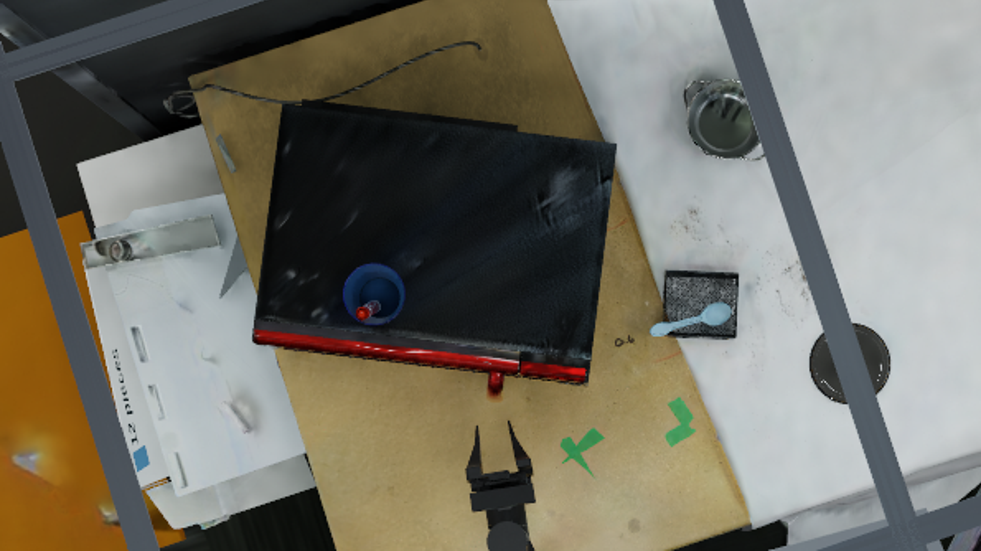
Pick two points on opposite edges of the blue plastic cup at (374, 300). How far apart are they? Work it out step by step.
Real size ≈ 8.8 cm
Opposite edges: (374, 263), (374, 324)
Apparent size = 324 − 263 = 61 px
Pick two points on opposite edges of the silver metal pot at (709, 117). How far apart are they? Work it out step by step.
Real size ≈ 12.8 cm
Opposite edges: (705, 80), (732, 159)
Apparent size = √((732 − 705)² + (159 − 80)²) = 83 px
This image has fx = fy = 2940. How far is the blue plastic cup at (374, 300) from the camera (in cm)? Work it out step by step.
Distance = focal length × real size / apparent size = 2940 × 8.8 / 61 = 424.1 cm
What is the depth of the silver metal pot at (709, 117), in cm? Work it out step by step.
Distance = focal length × real size / apparent size = 2940 × 12.8 / 83 = 453.4 cm
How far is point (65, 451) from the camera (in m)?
5.13
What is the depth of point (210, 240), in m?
4.69
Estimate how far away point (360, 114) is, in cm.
417.6
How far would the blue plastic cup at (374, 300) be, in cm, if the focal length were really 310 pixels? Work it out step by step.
Distance = focal length × real size / apparent size = 310 × 8.8 / 61 = 44.7 cm
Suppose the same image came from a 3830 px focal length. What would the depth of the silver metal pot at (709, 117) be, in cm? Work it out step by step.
Distance = focal length × real size / apparent size = 3830 × 12.8 / 83 = 590.7 cm
